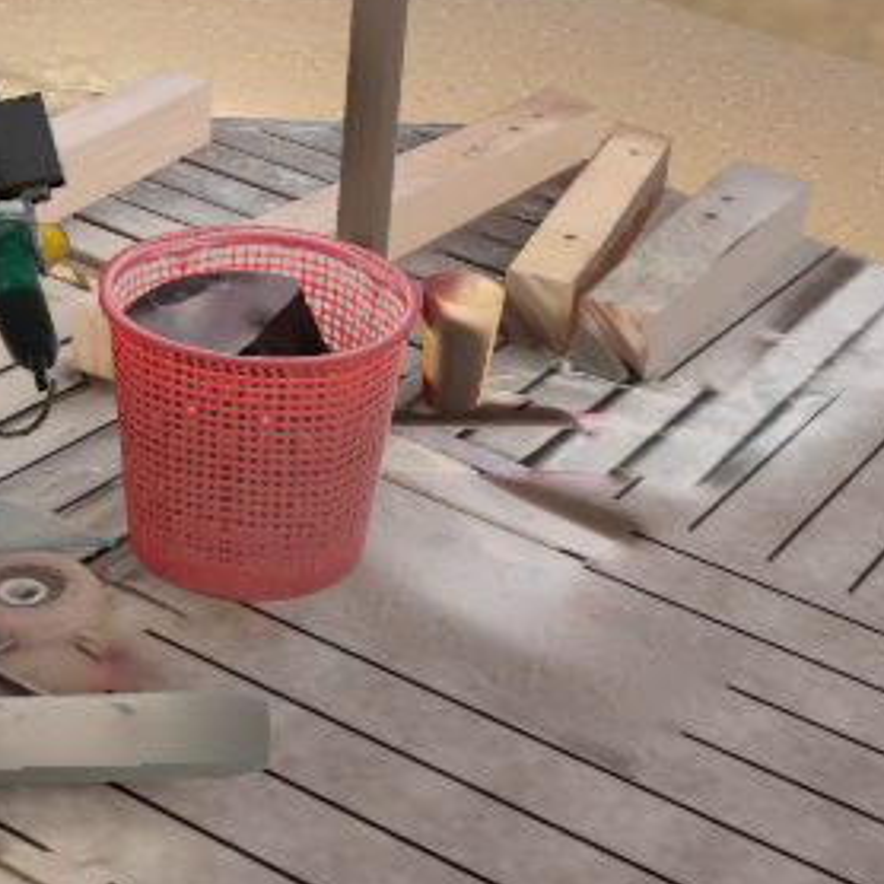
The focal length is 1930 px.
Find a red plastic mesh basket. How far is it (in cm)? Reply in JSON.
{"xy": [240, 504], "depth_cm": 150.2}
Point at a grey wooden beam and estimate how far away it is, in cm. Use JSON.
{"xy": [647, 303], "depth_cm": 197.0}
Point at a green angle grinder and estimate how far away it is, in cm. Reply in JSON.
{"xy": [7, 252], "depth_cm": 186.2}
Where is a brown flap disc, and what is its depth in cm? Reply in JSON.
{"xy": [65, 580], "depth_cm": 153.7}
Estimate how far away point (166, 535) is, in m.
1.541
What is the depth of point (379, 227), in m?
1.755
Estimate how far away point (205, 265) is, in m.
1.625
